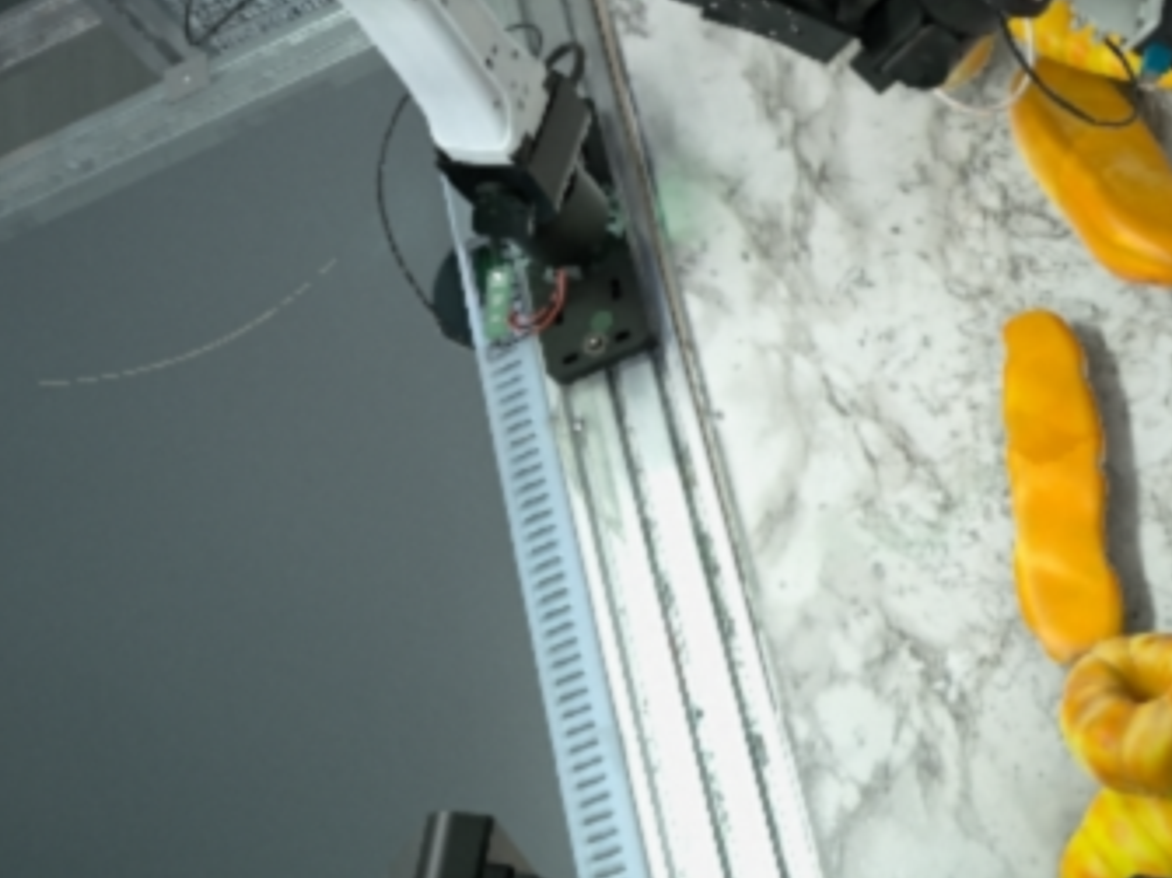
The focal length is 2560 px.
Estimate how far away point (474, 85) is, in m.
1.41
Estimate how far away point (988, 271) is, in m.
1.49
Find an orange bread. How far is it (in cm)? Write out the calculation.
Location: (1079, 592)
Edges: (1011, 491), (1104, 480)
Size in pixels = √((1104 - 1011)² + (491 - 480)²) = 94 px
Actual size ≈ 5.1 cm
Depth = focal length × actual size / size in pixels = 2560 × 5.1 / 94 = 138.9 cm
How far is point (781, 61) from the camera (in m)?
1.63
